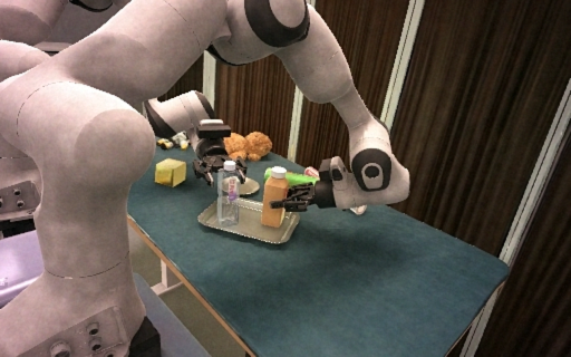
Q1. what is distance between the clear water bottle @ (225, 181) and the spot at pixel (222, 291)
Round it. Tell me briefly.
A1. Going straight from the clear water bottle @ (225, 181) to the spot at pixel (222, 291) covers 27 cm.

Q2. what is distance between the spot at pixel (402, 151) and the yellow cube @ (166, 167)
Round it. Tell me briefly.
A2. Going straight from the spot at pixel (402, 151) to the yellow cube @ (166, 167) covers 75 cm.

Q3. what is distance between the spot at pixel (366, 156) and the spot at pixel (45, 322)
Round it. Tell me briefly.
A3. Going straight from the spot at pixel (366, 156) to the spot at pixel (45, 322) covers 62 cm.

